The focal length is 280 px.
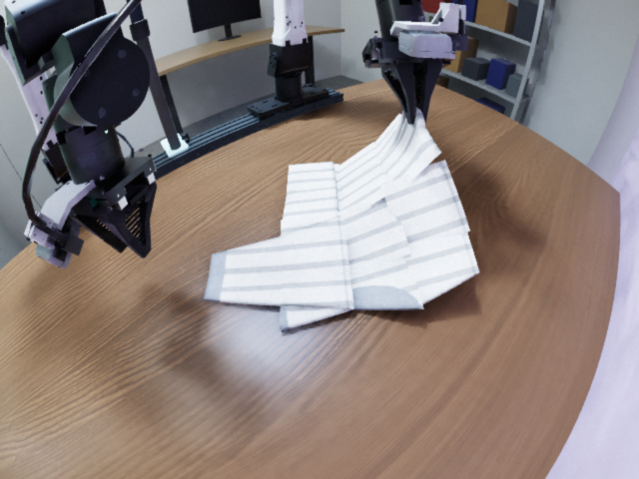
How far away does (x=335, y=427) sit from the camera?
8.64 inches

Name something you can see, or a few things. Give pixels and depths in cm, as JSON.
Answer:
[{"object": "sweatshirt", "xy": [339, 254], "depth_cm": 32.5}]

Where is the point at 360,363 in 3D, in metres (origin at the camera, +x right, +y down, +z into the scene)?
(0.042, 0.126, 0.261)

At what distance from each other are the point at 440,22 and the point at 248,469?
0.442 meters

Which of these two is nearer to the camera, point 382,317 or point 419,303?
point 419,303

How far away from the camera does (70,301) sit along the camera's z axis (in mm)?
302

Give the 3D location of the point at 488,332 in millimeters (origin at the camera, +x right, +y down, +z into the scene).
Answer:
(196, 108, 269)

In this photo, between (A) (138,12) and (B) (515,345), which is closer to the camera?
(B) (515,345)

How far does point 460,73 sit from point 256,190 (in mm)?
2023

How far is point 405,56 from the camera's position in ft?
0.791

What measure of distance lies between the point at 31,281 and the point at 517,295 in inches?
31.87

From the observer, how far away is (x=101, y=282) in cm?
32.6

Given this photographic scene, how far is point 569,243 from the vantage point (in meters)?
0.345

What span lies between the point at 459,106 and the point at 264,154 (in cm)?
59.1

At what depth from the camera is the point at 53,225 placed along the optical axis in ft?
0.475

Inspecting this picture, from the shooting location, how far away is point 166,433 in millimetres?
206

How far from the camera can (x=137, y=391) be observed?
0.233 meters

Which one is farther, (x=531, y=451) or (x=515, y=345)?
(x=515, y=345)
